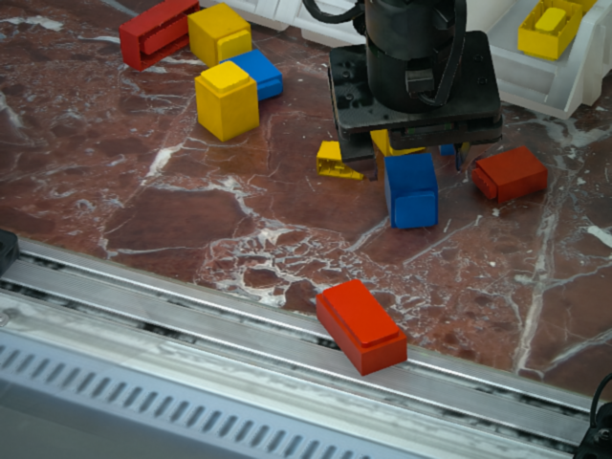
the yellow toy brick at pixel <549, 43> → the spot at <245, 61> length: 22 cm
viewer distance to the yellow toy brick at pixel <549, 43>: 160 cm
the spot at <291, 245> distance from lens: 146 cm
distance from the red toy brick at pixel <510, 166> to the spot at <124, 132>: 28 cm
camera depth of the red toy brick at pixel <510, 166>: 150 cm
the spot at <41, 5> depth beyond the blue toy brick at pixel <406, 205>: 25 cm
